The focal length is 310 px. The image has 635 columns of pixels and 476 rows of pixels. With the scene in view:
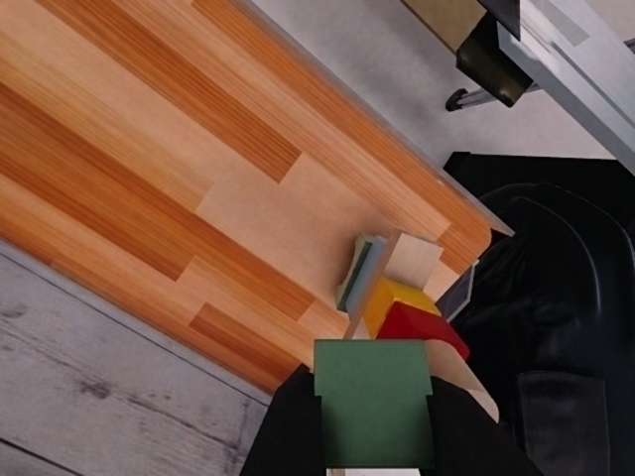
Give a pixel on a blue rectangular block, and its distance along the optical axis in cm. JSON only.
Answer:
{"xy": [369, 262], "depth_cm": 22.2}

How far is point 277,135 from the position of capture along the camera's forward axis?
0.236 meters

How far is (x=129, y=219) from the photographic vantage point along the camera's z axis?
0.820 feet

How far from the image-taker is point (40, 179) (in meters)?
0.239

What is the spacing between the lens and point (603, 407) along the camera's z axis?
0.328 m

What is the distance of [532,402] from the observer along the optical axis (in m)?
0.319

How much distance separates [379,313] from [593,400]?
31.4 centimetres

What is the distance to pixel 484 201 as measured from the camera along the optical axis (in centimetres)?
52.8

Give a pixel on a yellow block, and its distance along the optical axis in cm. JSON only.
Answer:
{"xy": [414, 296], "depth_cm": 17.9}

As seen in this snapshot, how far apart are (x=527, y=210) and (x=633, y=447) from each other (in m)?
0.298

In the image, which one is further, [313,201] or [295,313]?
[295,313]

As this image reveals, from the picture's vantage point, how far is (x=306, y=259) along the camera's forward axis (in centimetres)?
26.5

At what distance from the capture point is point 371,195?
0.827 feet

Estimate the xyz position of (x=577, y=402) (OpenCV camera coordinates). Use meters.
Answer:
(0.267, 0.168, 0.322)

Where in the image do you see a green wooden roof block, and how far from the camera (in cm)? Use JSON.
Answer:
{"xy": [362, 406], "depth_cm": 7.5}

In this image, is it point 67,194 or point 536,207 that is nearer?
point 67,194

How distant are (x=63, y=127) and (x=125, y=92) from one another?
2.13 inches

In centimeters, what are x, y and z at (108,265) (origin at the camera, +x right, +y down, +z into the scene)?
(-17.3, 2.3, 26.0)

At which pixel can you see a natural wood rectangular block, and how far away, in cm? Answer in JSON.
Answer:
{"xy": [412, 261], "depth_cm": 19.0}

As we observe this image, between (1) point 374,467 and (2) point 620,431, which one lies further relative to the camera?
(2) point 620,431

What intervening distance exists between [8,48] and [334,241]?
266mm
